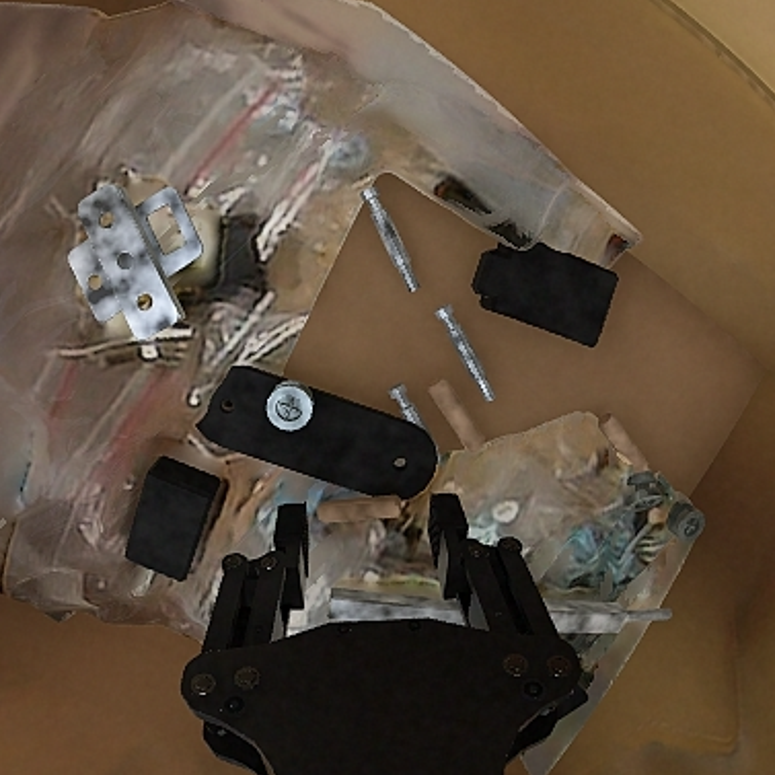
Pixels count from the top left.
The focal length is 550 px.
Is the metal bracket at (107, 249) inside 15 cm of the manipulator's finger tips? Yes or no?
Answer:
yes
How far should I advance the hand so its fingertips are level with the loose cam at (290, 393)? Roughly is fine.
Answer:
about 2 cm
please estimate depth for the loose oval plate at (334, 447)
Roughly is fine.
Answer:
about 19 cm
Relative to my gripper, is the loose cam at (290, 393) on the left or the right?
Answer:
left
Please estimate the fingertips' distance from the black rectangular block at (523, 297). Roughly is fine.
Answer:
about 9 cm
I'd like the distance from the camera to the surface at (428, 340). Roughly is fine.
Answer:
about 19 cm
